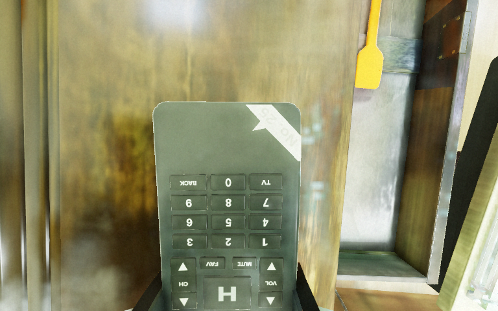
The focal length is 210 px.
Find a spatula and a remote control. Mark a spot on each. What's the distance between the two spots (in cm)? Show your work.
Spatula: at (373, 74), depth ~ 42.2 cm
Remote control: at (225, 159), depth ~ 7.4 cm
Gap in the image plane ~ 31.0 cm
Depth gap = 42.2 - 7.4 = 34.8 cm
Distance = sqrt(gap in the image plane**2 + depth gap**2) = sqrt(31.0**2 + 34.8**2) = 46.6 cm
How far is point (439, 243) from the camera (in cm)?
38.8
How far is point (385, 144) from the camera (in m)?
0.457
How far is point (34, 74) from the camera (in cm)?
7.7
